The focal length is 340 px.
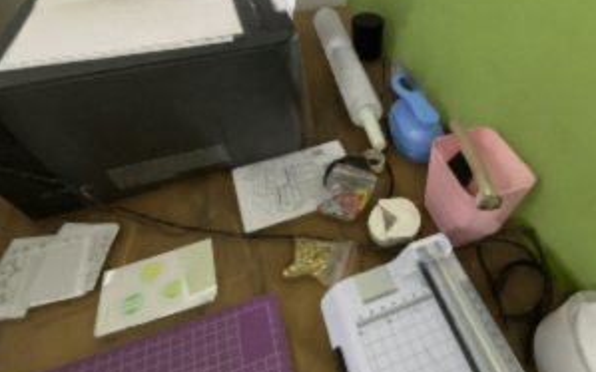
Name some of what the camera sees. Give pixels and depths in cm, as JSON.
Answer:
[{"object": "black printer", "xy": [140, 134], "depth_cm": 43.7}]

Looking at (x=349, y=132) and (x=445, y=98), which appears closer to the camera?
(x=445, y=98)

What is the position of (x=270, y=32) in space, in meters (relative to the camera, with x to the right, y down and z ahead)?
(-0.025, -0.177, 0.401)

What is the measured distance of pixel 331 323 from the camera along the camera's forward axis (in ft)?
1.012

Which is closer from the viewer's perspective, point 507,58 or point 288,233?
point 507,58

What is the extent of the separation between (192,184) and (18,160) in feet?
0.530

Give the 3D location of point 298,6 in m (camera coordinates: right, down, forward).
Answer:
(0.012, -0.440, 0.830)

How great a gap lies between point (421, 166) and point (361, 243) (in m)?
0.154

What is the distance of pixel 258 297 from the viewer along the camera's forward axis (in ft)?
1.253

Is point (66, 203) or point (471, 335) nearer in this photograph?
point (471, 335)

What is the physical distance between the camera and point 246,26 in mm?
415

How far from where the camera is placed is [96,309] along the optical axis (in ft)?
1.354

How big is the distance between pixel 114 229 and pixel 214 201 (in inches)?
4.25

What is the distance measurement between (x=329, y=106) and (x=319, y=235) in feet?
0.812

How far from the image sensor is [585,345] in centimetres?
20.3

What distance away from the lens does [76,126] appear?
41.6 cm

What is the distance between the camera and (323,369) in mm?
330

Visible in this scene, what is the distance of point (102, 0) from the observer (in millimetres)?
481
